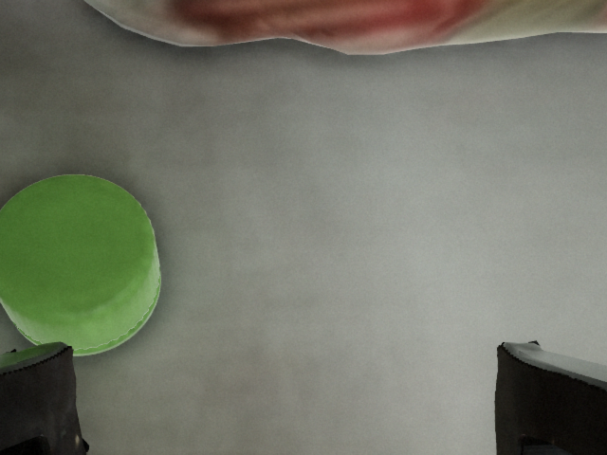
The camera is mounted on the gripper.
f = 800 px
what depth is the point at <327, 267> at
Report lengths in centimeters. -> 16.4 centimeters
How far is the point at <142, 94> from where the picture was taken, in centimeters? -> 17.7 centimeters
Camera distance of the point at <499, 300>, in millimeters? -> 165 millimeters
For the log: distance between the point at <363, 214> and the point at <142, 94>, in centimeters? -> 5.5 centimeters
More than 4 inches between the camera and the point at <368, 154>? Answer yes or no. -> yes
